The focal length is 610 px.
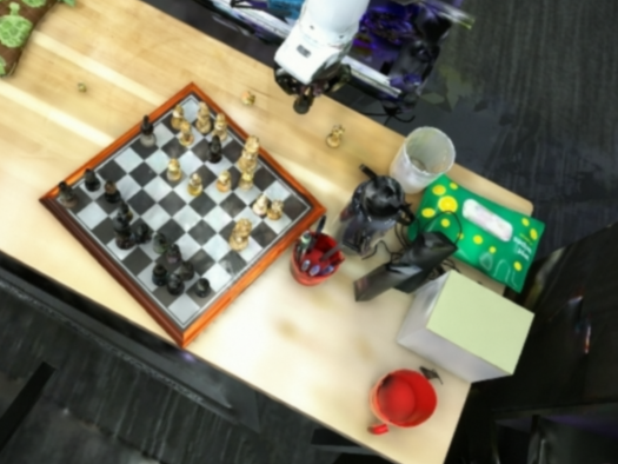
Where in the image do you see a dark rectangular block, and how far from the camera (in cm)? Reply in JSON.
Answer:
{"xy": [376, 278], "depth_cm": 103.1}

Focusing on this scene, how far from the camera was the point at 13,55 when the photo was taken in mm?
1141

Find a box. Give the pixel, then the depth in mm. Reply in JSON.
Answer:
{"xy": [454, 338], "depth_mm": 993}

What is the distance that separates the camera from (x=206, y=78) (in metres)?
1.23

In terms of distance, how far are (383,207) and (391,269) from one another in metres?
0.10

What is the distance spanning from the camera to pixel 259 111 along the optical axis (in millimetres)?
1231

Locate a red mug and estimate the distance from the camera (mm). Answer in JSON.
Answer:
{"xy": [392, 400], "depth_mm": 1088}

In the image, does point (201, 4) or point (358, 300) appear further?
point (201, 4)

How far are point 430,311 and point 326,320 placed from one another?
0.656ft

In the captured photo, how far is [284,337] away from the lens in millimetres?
1094

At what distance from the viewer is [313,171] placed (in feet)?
3.97

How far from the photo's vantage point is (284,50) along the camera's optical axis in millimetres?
866

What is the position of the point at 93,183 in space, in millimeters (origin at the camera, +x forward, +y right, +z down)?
(1076, -389, -88)

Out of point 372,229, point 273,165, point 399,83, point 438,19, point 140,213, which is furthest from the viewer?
point 438,19

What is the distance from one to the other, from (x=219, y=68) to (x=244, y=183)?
0.907ft

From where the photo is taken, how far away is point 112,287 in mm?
1061

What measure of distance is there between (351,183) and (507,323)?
401 mm

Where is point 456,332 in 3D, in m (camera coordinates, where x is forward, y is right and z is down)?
(0.996, 0.238, 0.163)

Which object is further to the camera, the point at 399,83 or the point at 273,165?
the point at 399,83

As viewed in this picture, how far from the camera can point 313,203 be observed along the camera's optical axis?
3.829 ft
